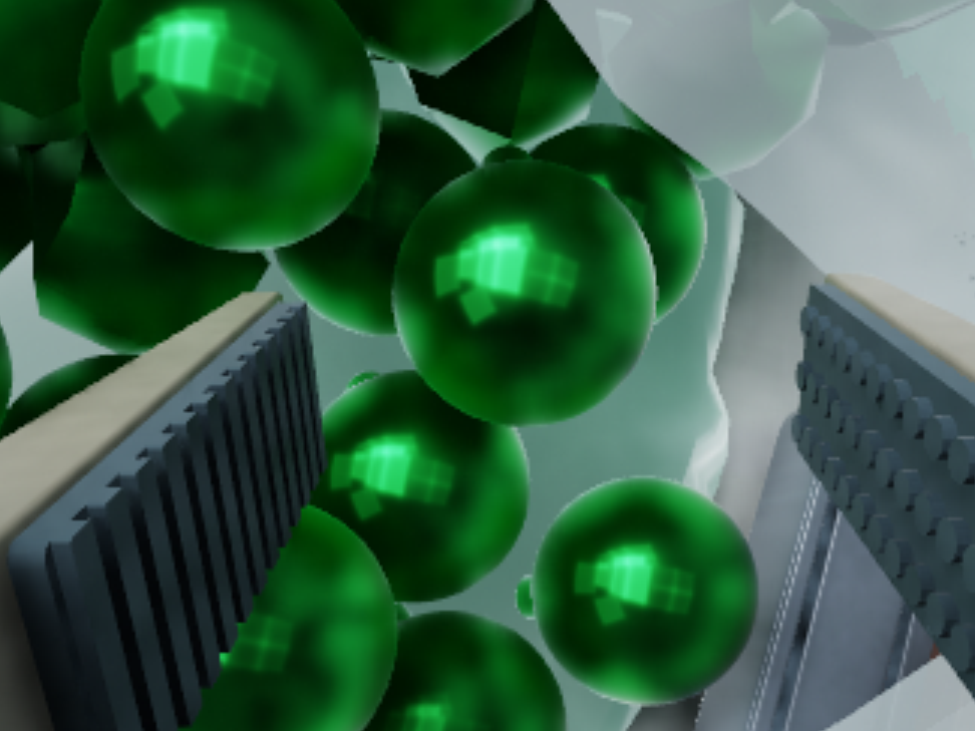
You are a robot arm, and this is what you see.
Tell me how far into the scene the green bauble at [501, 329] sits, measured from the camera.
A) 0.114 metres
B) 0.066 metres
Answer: A
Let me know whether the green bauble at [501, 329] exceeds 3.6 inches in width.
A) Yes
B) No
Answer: B
